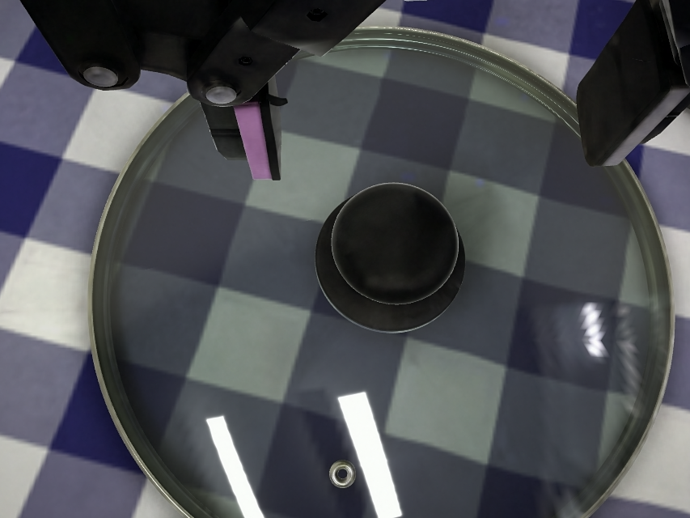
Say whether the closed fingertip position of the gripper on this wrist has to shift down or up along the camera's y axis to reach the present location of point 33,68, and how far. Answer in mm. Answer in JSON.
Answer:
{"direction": "up", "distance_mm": 65}

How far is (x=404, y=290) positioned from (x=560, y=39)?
18.0cm

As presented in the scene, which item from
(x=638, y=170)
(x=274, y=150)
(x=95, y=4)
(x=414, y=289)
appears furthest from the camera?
(x=638, y=170)

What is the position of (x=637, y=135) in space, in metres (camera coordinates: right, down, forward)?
(0.064, -0.027, 0.141)

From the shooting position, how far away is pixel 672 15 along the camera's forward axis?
0.303 ft

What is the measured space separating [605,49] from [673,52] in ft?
0.09

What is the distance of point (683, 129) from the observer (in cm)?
31.5

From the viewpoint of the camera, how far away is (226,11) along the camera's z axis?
10.0cm

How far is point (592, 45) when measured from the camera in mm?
329

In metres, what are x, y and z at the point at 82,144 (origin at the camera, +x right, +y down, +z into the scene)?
(-0.121, -0.053, 0.303)

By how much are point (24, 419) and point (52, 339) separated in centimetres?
3.3

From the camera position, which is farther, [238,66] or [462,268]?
[462,268]

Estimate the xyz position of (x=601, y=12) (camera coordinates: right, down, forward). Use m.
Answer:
(0.132, -0.127, 0.335)

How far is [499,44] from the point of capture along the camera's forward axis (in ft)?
1.07

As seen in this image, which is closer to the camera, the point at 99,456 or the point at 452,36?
the point at 99,456

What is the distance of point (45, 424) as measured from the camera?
26.5 centimetres

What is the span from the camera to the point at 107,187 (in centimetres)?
29.7

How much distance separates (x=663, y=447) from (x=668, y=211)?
107mm

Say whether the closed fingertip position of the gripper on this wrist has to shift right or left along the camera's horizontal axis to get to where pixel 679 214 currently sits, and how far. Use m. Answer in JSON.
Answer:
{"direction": "right", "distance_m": 0.134}

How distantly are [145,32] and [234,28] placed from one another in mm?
17

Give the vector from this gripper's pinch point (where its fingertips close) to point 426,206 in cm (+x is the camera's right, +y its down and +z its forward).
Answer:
(0.8, 0.8, 6.8)

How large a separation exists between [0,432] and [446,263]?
19.0cm

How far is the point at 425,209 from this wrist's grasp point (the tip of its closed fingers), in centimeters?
6.8

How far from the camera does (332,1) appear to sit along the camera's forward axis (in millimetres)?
86

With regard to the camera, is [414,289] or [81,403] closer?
[414,289]

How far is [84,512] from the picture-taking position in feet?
0.84

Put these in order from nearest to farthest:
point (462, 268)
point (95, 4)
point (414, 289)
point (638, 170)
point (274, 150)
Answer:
point (95, 4) → point (274, 150) → point (414, 289) → point (462, 268) → point (638, 170)
